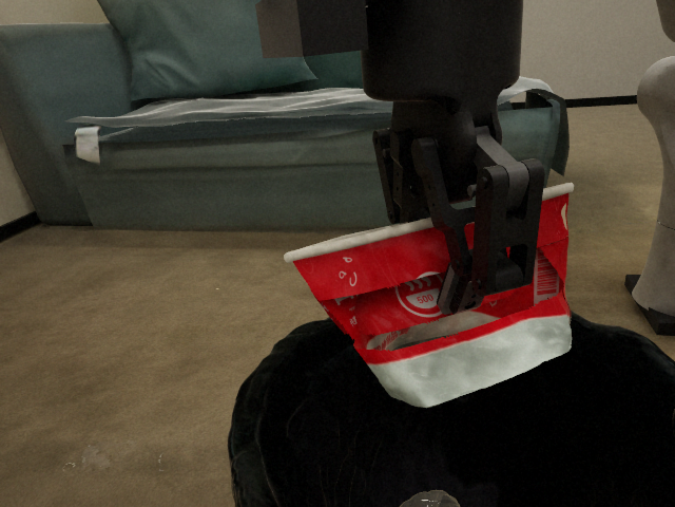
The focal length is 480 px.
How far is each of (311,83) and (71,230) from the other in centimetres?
96.6

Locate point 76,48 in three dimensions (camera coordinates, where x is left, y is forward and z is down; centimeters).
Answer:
(82.6, 153.0, -64.9)

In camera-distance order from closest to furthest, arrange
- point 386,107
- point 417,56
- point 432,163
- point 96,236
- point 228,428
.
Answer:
point 417,56
point 432,163
point 228,428
point 386,107
point 96,236

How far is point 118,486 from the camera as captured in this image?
58.2 centimetres

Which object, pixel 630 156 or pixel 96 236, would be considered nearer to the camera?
pixel 96 236

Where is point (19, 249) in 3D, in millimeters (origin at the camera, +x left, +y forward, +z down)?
(923, 1403, -11)

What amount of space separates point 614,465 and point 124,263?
117.1 centimetres

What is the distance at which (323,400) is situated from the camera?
0.36 meters

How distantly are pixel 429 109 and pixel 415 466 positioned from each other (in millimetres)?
333

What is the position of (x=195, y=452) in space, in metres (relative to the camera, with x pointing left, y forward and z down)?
(0.182, 0.621, 0.255)

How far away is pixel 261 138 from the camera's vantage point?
121.6 centimetres

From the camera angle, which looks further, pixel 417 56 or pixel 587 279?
pixel 587 279

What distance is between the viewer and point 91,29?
1599 millimetres

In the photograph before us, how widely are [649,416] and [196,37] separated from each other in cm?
169.8

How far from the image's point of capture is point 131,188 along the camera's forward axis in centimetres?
137.5

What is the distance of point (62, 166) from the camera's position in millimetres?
1458

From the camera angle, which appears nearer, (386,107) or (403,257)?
(403,257)

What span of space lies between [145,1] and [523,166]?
180.1 cm

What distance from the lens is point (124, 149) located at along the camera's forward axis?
1.33 metres

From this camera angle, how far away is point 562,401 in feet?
1.21

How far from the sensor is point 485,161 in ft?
0.68

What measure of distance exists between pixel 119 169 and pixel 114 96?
1.477 feet

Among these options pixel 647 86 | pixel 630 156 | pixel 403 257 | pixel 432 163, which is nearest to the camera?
pixel 432 163
